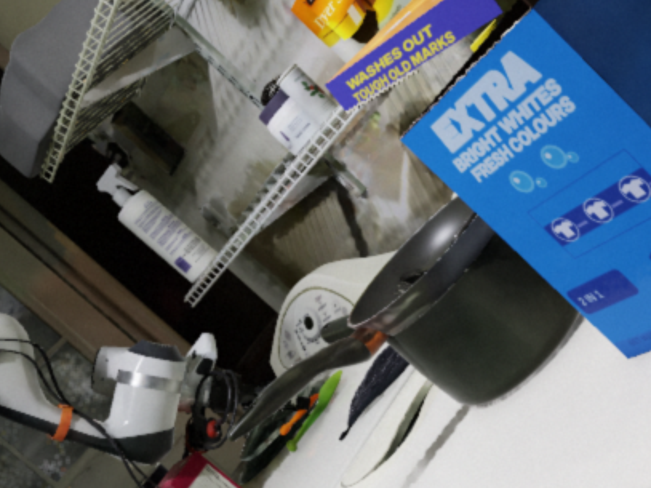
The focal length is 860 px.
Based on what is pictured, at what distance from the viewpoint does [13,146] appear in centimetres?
167.5

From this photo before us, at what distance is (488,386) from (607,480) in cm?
24.0

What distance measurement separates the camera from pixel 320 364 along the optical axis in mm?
786

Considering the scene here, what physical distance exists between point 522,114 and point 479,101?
0.030 meters

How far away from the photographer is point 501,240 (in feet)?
2.512

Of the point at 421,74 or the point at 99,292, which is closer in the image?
the point at 421,74

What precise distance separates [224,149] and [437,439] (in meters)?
1.197

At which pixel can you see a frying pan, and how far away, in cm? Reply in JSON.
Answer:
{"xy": [389, 319], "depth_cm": 77.5}

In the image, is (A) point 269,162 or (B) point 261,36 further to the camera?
(A) point 269,162

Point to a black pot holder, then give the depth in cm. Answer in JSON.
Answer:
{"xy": [371, 384], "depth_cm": 120.6}

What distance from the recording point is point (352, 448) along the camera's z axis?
3.602ft

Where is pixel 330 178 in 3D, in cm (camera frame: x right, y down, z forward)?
(1.1, -13.7, 180.3)

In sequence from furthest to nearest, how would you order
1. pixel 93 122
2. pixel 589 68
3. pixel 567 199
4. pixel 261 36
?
pixel 93 122 > pixel 261 36 > pixel 567 199 > pixel 589 68

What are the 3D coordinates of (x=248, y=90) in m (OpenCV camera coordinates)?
(-0.153, -0.306, 1.735)

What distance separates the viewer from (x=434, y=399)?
963 millimetres

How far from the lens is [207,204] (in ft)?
6.855

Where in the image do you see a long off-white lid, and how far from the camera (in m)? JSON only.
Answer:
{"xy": [375, 458], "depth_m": 0.938}

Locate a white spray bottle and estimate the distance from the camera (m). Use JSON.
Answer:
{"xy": [165, 239], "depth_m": 1.717}

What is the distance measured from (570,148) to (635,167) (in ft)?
0.138

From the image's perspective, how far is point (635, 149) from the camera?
505mm

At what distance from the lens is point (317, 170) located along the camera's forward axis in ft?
5.693
